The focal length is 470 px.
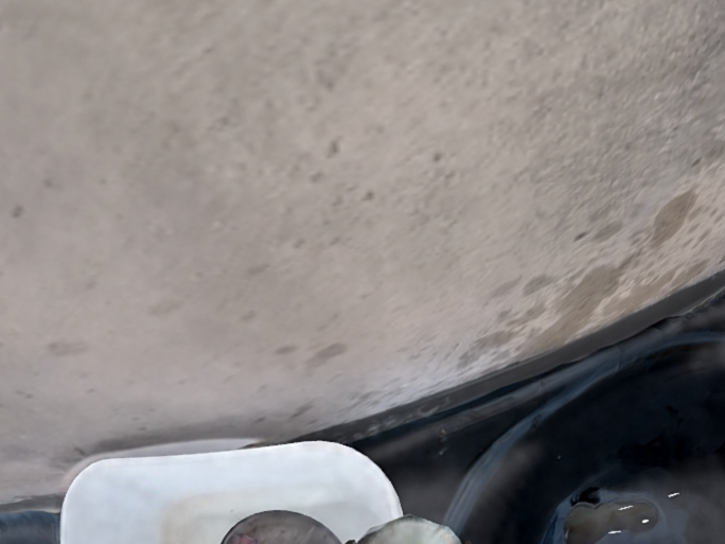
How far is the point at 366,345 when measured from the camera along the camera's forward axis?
0.190 m

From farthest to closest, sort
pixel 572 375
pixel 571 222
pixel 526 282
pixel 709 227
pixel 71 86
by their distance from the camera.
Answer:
pixel 572 375 → pixel 709 227 → pixel 526 282 → pixel 571 222 → pixel 71 86

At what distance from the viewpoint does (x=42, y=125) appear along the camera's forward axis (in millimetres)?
77

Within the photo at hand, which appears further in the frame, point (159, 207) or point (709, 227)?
point (709, 227)

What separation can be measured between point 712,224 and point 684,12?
0.556 feet

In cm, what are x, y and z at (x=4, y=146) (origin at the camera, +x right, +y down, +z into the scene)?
(-7.7, -2.4, 7.7)

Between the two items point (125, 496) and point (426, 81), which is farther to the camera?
point (125, 496)

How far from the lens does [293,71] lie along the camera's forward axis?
8.5 cm

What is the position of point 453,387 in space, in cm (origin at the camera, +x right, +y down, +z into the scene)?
(5.5, 7.2, 28.0)

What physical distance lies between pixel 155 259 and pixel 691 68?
0.537 feet

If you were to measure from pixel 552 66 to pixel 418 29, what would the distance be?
0.124ft

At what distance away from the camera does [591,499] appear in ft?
1.264

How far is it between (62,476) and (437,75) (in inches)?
12.12

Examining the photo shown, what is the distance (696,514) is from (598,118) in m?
0.483

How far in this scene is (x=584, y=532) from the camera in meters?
0.374

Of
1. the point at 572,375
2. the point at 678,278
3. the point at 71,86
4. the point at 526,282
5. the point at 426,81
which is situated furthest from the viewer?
the point at 572,375

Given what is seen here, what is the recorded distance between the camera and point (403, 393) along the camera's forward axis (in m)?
0.255

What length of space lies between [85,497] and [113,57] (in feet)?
0.758

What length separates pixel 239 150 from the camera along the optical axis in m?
0.097

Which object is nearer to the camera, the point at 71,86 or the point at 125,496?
the point at 71,86

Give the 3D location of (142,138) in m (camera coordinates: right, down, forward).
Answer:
(-0.046, -0.027, 0.087)

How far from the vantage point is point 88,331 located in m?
0.133

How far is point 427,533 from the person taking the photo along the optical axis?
0.429 ft
